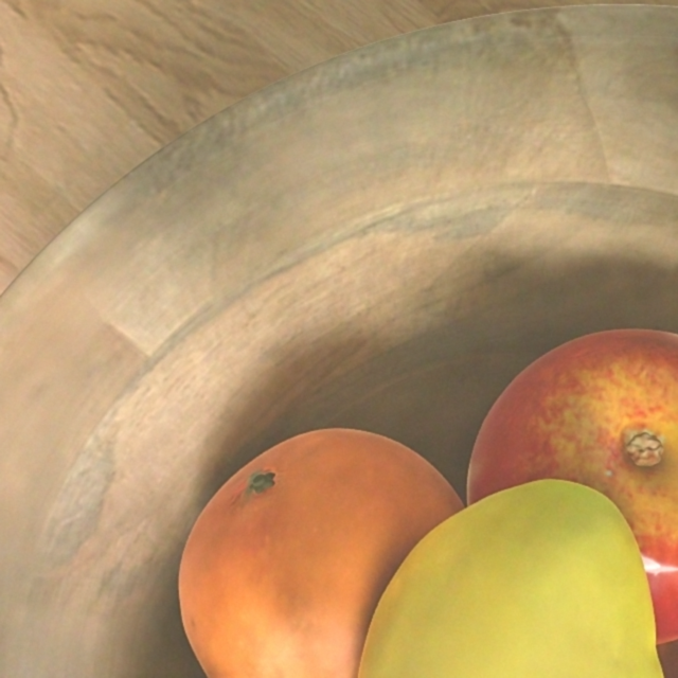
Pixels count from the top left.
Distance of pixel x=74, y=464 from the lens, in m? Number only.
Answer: 0.200
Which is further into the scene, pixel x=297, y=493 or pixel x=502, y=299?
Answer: pixel x=502, y=299
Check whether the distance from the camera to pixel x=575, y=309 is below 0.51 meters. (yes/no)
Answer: Yes.
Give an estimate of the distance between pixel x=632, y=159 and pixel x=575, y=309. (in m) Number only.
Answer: 0.049
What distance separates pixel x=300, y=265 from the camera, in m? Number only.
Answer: 0.208
